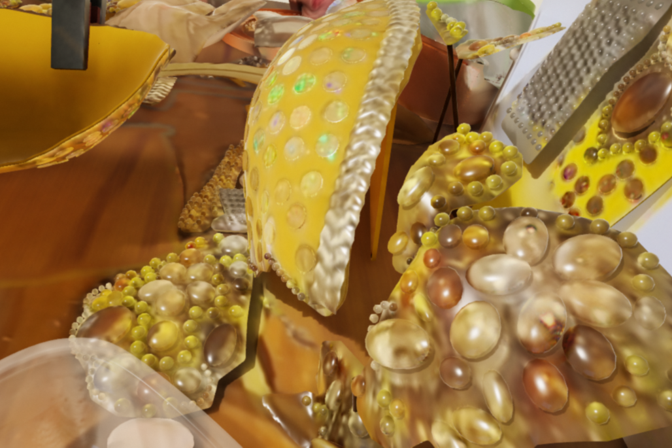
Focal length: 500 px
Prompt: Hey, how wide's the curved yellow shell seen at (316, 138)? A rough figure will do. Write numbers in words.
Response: Seven centimetres

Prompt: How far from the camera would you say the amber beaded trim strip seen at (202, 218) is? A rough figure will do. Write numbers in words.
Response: Thirty-one centimetres

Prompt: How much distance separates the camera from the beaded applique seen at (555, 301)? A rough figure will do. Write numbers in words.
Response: Fourteen centimetres

